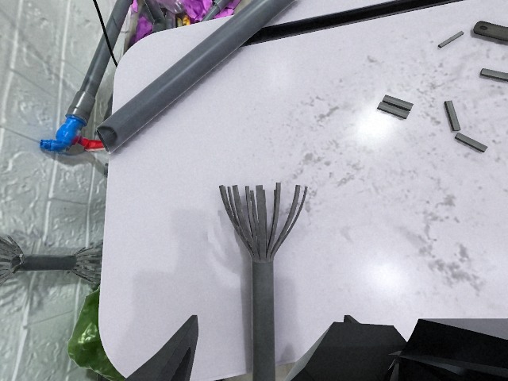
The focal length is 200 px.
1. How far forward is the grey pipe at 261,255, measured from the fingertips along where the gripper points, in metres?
Looks like 0.042 metres.
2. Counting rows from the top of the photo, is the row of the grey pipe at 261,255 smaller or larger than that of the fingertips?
The row number is smaller for the grey pipe at 261,255.
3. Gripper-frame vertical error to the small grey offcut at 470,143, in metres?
Go 0.100 metres up.
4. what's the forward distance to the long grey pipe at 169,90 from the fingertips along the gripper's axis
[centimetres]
14.6 centimetres ahead.
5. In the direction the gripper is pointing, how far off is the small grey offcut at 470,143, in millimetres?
96 millimetres along the approach axis.
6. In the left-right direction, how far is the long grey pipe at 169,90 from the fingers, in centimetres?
Should be 10.1 centimetres to the left.
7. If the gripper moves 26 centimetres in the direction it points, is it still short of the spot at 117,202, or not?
no
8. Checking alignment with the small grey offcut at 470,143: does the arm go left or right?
Right, I think.
